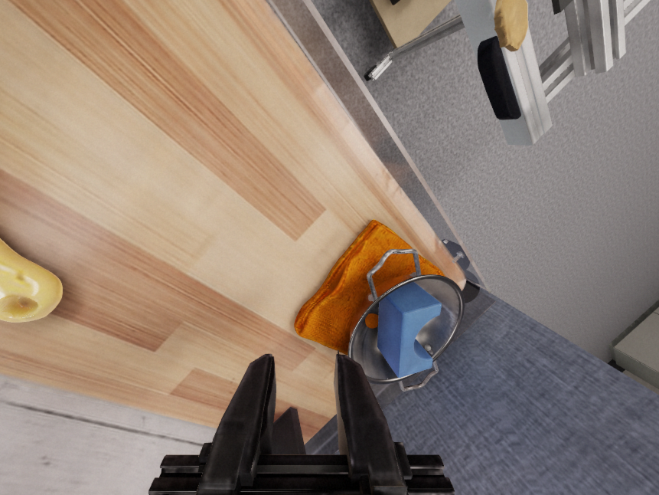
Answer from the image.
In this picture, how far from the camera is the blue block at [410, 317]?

Depth: 16.0 cm.

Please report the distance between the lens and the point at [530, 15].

About 79.1 cm.

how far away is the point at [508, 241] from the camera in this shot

It's roughly 126.4 cm from the lens.

